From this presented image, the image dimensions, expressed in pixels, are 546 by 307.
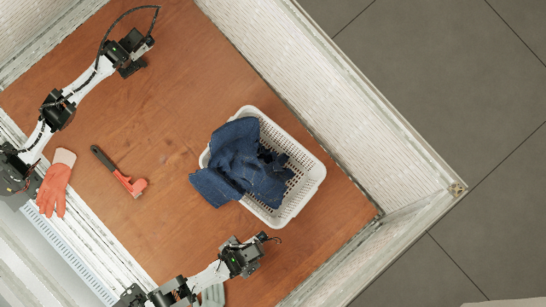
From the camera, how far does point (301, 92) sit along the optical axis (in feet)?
14.178

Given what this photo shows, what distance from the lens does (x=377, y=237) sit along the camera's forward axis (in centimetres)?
444.3

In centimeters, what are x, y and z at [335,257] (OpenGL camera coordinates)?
(20.6, -34.1, -457.4)

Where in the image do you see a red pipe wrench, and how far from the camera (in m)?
(135, 189), 4.466 m

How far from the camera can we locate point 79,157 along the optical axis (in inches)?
176.48

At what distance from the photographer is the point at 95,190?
14.678 ft

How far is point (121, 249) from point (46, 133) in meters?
0.504

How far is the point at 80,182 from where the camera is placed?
4.473m

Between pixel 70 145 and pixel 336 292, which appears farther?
pixel 70 145

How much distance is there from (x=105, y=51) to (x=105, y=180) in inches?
20.00

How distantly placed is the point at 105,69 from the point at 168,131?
17.46 inches

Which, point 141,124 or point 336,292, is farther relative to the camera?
point 141,124

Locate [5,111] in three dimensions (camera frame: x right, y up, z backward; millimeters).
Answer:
(-861, 136, -4478)

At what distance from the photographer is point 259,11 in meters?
3.961

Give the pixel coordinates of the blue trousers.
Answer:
(229, 159)

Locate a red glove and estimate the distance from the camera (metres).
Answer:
(55, 189), 4.443 metres

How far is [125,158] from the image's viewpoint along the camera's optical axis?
14.751ft

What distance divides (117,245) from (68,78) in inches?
22.23

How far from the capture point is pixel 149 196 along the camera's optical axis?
4.488 meters

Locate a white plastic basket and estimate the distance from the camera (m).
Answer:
(275, 221), 4.466 m
